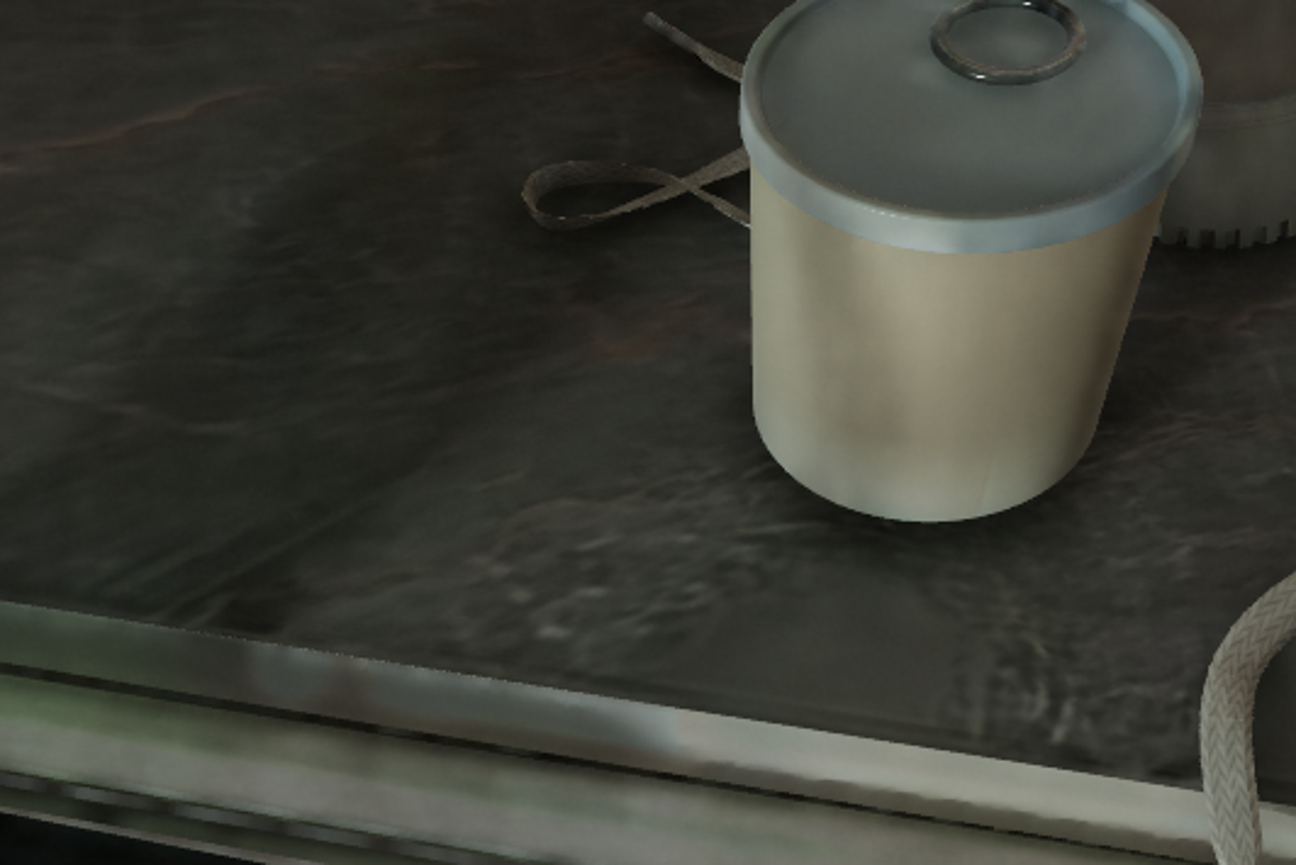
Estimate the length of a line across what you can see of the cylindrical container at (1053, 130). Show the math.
Actual size ≈ 6.7 cm
Opposite edges: (750, 237), (1152, 237)
Size in the image = 1152 − 750 = 402 px
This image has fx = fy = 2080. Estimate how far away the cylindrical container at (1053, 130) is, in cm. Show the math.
Distance = focal length × actual size ÷ size in the image = 2080 × 6.7 ÷ 402 = 34.7 cm
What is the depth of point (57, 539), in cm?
40.1
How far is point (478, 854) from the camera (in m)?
0.373
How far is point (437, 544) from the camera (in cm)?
39.3
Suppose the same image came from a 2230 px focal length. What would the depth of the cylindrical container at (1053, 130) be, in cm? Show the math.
Distance = focal length × actual size ÷ size in the image = 2230 × 6.7 ÷ 402 = 37.2 cm
